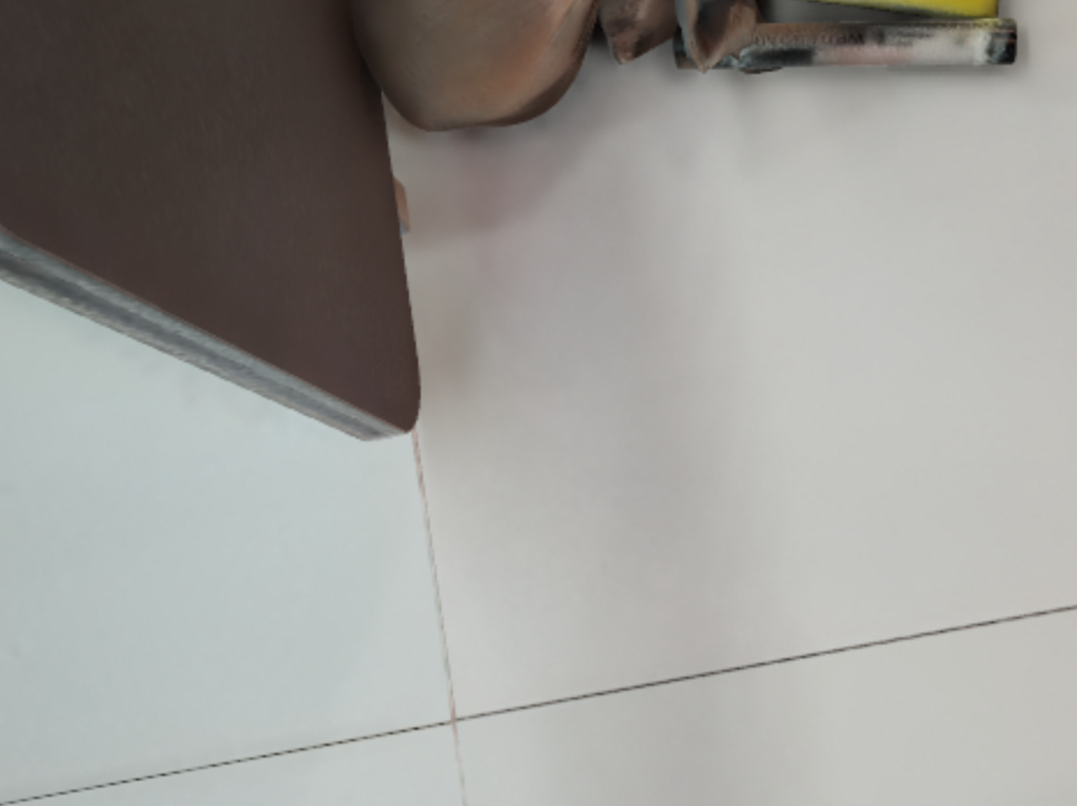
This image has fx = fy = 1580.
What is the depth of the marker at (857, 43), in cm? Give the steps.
Actual size ≈ 10.1 cm
Opposite edges: (751, 45), (1016, 41)
Size in the image = sqrt((1016 - 751)^2 + (45 - 41)^2) = 265 px
Distance from the camera = focal length * actual size / size in the image = 1580 * 10.1 / 265 = 60.2 cm
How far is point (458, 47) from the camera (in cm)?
56.7
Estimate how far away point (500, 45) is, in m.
0.569
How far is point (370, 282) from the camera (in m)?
0.553
